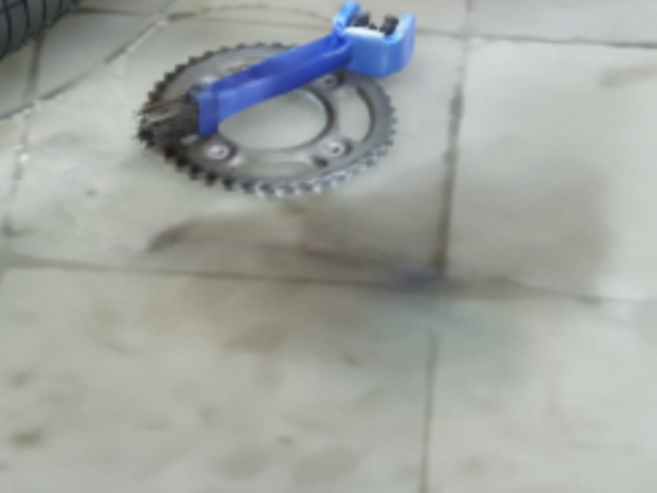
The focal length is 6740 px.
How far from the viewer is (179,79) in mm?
4528

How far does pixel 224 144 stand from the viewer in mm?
4471

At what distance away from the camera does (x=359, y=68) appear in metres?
4.535

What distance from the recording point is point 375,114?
4.501 meters

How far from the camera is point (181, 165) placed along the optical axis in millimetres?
4451
